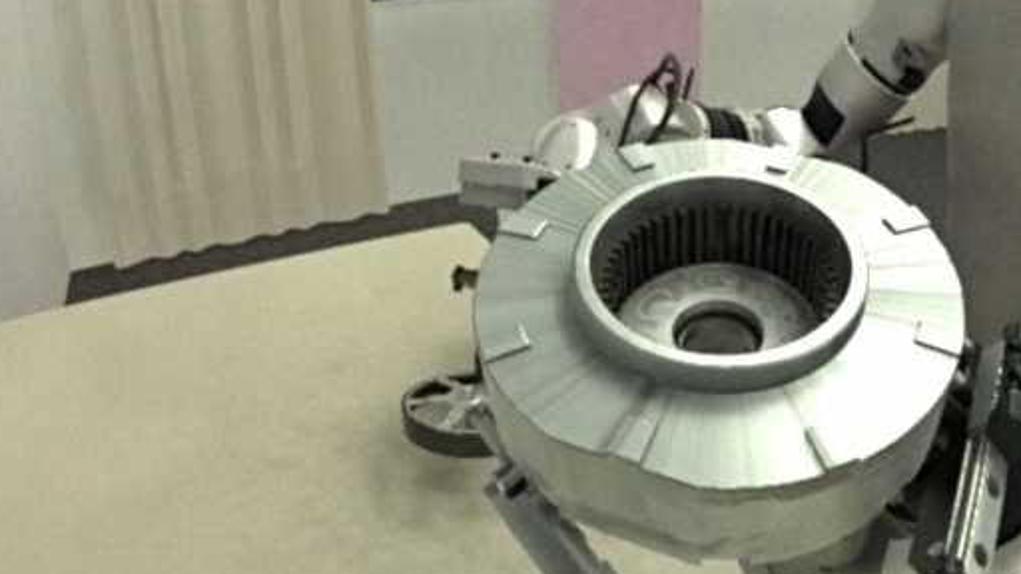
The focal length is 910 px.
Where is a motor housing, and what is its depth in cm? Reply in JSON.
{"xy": [768, 238], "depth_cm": 19.0}
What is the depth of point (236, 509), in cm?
52.6
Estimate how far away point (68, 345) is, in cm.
72.2
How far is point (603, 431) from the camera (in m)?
0.15
